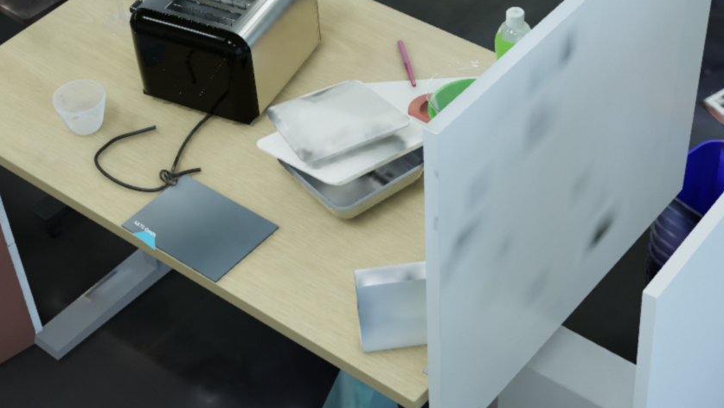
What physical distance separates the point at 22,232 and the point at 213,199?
3.923 ft

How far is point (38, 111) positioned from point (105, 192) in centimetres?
27.0

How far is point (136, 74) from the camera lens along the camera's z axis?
2630 mm

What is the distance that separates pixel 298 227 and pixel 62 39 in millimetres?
717

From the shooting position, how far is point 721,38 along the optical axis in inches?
149.76

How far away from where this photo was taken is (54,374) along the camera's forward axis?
3.09 meters

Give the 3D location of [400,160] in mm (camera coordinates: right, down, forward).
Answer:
(65, -74, 2411)

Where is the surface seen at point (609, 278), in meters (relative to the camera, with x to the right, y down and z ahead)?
(0.559, 0.168, 3.202)

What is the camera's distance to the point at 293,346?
3.11 meters

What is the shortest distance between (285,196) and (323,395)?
76.4 cm

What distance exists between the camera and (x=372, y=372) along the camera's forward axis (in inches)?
82.22

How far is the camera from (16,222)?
344.4 cm

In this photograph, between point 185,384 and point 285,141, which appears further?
point 185,384

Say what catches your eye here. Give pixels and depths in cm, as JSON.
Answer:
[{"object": "small translucent plastic cup", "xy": [83, 101], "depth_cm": 254.1}, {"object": "dark flat rectangular slab", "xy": [186, 229], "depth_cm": 232.0}]

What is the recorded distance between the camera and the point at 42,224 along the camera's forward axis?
3.33 m

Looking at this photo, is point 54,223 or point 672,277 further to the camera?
point 54,223

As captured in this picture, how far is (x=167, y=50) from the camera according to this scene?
245.8 centimetres

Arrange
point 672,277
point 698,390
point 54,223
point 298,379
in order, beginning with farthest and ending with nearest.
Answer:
point 54,223, point 298,379, point 698,390, point 672,277
